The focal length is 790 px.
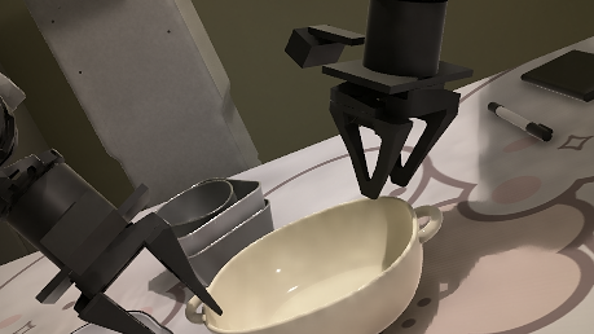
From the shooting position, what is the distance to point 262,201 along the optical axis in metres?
0.75

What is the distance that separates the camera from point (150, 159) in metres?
1.13

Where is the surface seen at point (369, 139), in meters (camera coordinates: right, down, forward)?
(0.087, -0.034, 0.948)

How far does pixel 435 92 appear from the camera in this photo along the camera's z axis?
586 millimetres

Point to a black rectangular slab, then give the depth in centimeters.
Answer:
(572, 78), 81.1 centimeters

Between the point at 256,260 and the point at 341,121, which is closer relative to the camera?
the point at 341,121

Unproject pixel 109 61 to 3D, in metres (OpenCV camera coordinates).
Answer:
(-0.258, -0.145, 1.081)

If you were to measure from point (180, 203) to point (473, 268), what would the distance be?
361mm

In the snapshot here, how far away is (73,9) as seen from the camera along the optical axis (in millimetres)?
1059

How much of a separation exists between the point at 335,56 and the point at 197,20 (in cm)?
56.8

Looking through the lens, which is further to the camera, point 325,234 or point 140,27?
point 140,27

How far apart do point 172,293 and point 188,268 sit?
0.24 meters

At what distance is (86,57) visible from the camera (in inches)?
42.48

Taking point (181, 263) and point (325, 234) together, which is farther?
point (325, 234)

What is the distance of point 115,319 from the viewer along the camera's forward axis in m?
0.52

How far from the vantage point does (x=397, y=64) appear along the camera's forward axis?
56.4 centimetres

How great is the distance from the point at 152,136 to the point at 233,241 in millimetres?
429

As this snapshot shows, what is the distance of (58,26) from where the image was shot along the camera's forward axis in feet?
3.50
